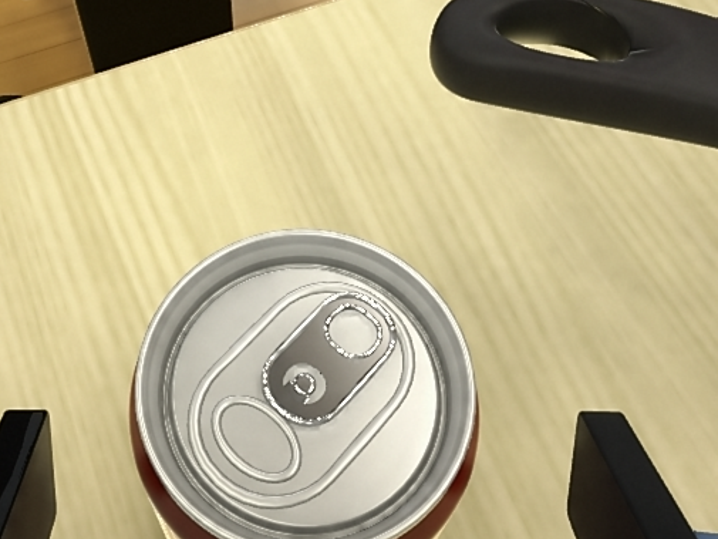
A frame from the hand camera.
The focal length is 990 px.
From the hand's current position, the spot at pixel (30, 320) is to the left.
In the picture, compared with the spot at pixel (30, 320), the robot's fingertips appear lower.
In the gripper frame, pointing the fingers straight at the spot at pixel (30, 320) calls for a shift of 71 mm left and 31 mm down.
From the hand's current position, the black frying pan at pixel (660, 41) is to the right.
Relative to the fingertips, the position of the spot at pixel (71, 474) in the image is lower.
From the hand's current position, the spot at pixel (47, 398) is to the left.
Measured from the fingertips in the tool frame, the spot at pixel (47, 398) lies 64 mm left, 45 mm down and 75 mm forward.
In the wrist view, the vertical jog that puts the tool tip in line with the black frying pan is 54 mm up.
